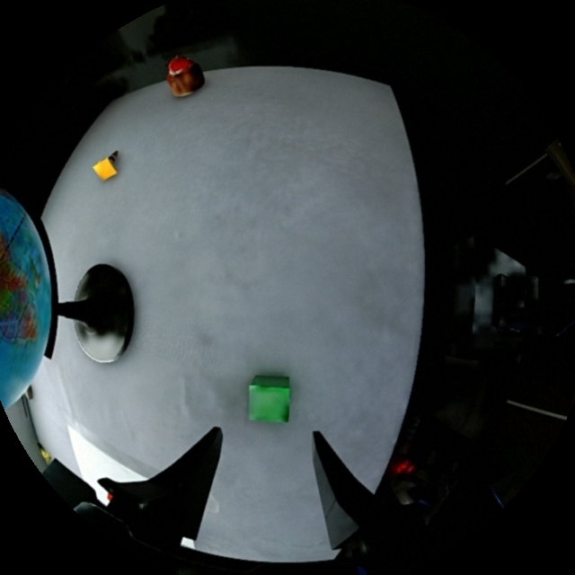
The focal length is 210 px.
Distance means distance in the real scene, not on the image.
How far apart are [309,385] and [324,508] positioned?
0.316ft

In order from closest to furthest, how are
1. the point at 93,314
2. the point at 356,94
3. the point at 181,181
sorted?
the point at 93,314 → the point at 181,181 → the point at 356,94

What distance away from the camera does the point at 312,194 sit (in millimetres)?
177

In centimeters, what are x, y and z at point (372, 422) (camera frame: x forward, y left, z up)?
(14.9, -7.4, -11.8)

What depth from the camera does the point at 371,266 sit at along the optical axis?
0.168 m

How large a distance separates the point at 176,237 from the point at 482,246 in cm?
33.3

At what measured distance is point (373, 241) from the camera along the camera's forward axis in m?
0.171

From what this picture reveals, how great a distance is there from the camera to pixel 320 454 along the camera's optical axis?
8.3cm

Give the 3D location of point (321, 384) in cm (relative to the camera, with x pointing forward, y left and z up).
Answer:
(15.5, -2.7, -7.6)

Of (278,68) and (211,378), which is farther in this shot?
(278,68)

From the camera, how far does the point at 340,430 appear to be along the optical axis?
0.149 m

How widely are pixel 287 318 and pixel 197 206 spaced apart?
13.1 cm

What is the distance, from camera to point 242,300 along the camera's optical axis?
16.4 cm

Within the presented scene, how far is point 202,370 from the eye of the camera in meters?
0.156

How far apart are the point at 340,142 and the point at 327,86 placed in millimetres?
134

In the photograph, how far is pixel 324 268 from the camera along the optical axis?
167mm

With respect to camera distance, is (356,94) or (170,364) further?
(356,94)
